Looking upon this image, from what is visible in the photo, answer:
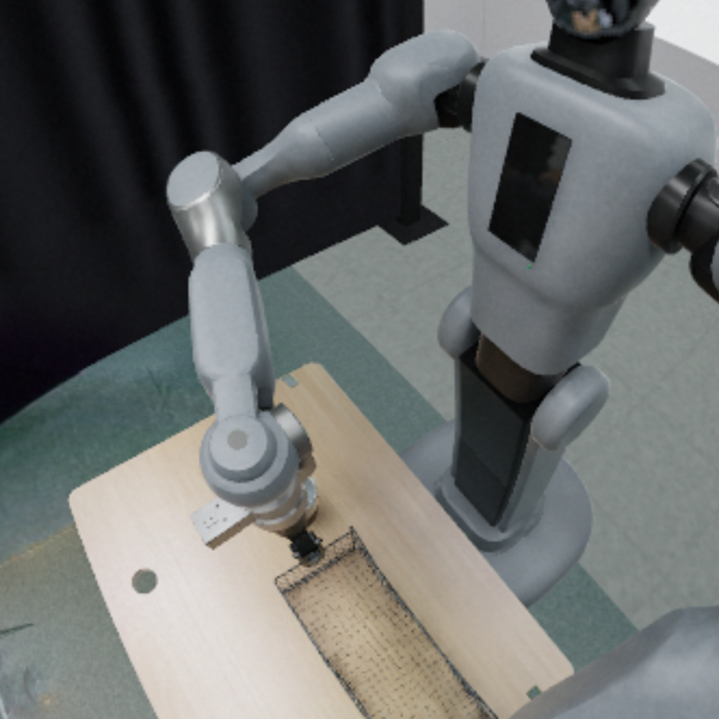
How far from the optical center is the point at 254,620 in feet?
2.555

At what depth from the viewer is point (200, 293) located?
0.532 metres

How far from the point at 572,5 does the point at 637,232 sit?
219 mm

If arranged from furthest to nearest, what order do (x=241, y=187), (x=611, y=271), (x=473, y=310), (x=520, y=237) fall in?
(x=473, y=310)
(x=241, y=187)
(x=520, y=237)
(x=611, y=271)

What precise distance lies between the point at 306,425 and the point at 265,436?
0.568 metres

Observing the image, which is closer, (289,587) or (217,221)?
(217,221)

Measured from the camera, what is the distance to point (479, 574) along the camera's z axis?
82.6 centimetres

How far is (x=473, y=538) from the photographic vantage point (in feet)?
3.993

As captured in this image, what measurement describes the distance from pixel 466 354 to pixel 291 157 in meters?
0.408

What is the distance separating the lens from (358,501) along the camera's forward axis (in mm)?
919

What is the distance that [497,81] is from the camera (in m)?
0.493

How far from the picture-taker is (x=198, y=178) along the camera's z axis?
1.959ft

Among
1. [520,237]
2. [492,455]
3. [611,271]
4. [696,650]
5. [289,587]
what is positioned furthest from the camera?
[492,455]

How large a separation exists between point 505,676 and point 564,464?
78.6cm

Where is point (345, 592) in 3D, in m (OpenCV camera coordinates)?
(-0.016, 0.380, 0.812)

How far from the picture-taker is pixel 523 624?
30.20 inches

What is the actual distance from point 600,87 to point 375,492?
73.3 cm

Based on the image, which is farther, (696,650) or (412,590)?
(412,590)

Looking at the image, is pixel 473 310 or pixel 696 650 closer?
pixel 696 650

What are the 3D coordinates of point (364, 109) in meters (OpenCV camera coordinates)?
(0.013, -0.306, 0.604)

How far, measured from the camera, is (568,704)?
229mm

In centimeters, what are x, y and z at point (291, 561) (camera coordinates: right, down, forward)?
(-10.9, 34.2, 84.6)

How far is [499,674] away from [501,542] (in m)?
0.494
